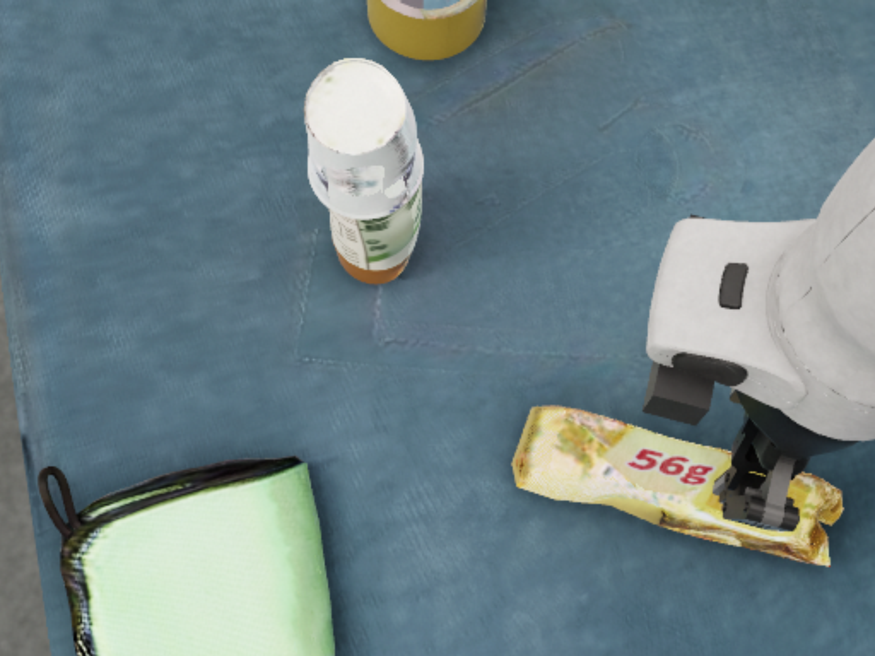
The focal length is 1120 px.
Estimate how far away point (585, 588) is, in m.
0.727
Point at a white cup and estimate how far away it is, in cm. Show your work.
Location: (366, 140)
Opposite edges: (307, 141), (416, 134)
Size in the image = sqrt((416 - 307)^2 + (141 - 134)^2) = 109 px
Actual size: about 6.1 cm
Depth = focal length * actual size / size in the image = 1120 * 6.1 / 109 = 62.7 cm
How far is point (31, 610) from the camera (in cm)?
143.0
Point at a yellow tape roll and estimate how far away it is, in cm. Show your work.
Location: (390, 28)
Opposite edges: (372, 29), (481, 29)
Size in the image = 481 - 372 = 109 px
Actual size: about 8.3 cm
Depth = focal length * actual size / size in the image = 1120 * 8.3 / 109 = 85.3 cm
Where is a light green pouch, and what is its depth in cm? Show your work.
Location: (229, 612)
Opposite edges: (63, 579), (324, 568)
Size in the image = sqrt((324 - 63)^2 + (579 - 568)^2) = 261 px
Actual size: about 15.4 cm
Depth = focal length * actual size / size in the image = 1120 * 15.4 / 261 = 66.1 cm
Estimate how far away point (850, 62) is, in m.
0.884
